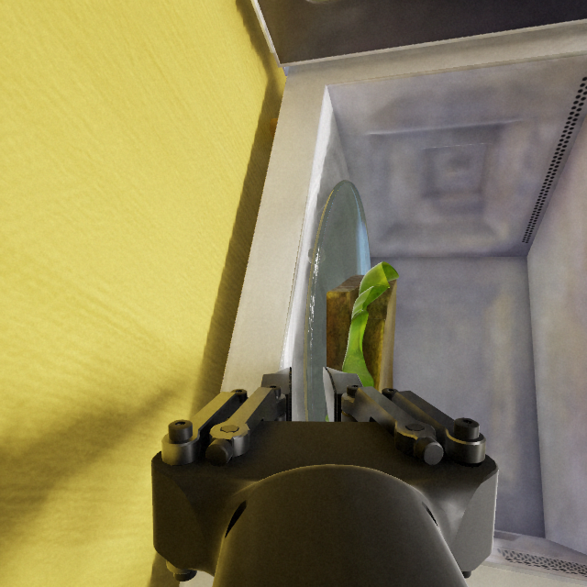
1. Report the depth value at the glass plate seen at (337,249). In cm, please. Say it as you would aloud.
thirty-three centimetres
2. what is distance between the glass plate seen at (337,249) and the spot at (191,488)
In cm, please. Say it as you would aloud.
twenty-five centimetres
3. Can you tell me whether the spot at (357,93) or the spot at (260,528) is closer to the camera?
the spot at (260,528)
4. Which is closer: the spot at (501,381), the spot at (562,257)?
the spot at (562,257)
5. Tell me the distance from the viewpoint to the spot at (191,488). In cm, please. Say it as you would aloud.
ten centimetres
6. What is the distance between the camera and the spot at (427,412)? In cm, please. Say it as you would aloud.
thirteen centimetres
